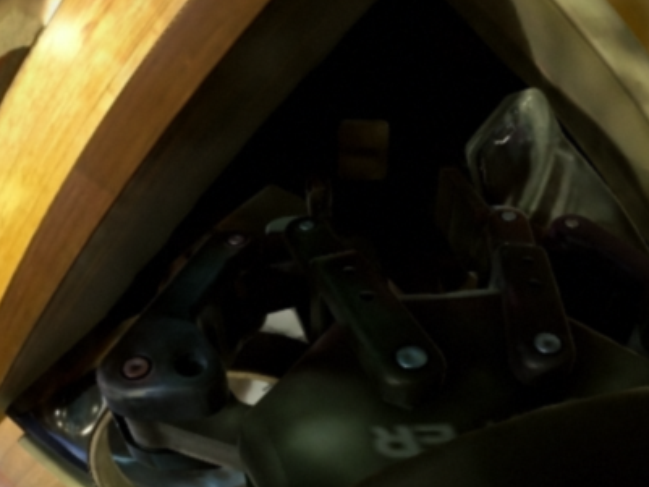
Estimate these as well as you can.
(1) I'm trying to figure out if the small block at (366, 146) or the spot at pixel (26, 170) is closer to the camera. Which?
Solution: The small block at (366, 146) is closest.
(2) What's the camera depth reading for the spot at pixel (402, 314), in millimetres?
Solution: I'd say 85 mm.
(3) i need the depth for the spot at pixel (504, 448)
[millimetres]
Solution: Maybe 40 mm.
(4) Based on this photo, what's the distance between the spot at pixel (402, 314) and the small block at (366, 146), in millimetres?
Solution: Estimated: 131 mm.
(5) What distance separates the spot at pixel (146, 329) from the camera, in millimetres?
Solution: It's 88 mm away.
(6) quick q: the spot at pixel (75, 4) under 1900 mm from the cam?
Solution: Yes
